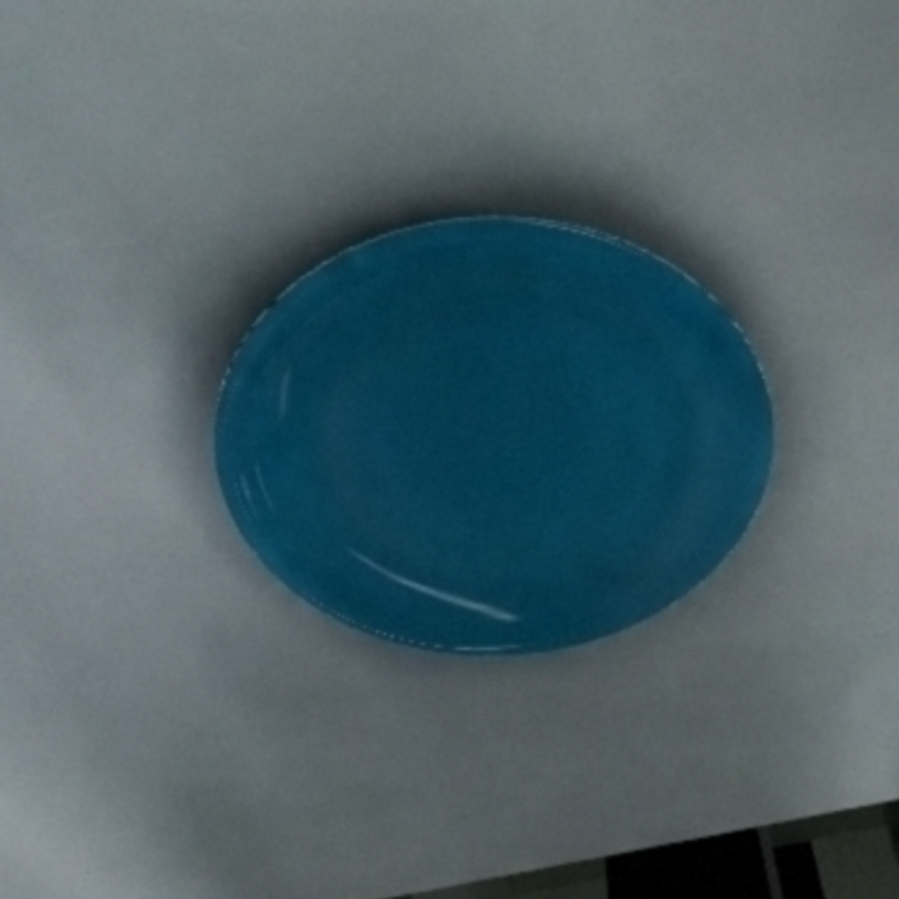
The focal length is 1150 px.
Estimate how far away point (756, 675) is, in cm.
25.7
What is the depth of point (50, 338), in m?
0.197
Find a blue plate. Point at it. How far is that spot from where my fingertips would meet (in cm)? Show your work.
Where the fingertips would meet: pixel (486, 745), depth: about 10.5 cm
Blue plate: pixel (392, 431), depth: about 20.5 cm
Forward = object depth - fingertip depth = 20.5 - 10.5 = 10.0 cm
Right of the fingertips: about -1.6 cm
Down from the fingertips: about -3.4 cm
Total distance = sqrt(forward^2 + right^2 + down^2) = sqrt(10.0^2 + (-1.6)^2 + (-3.4)^2) = 10.7 cm
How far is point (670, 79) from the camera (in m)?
0.168
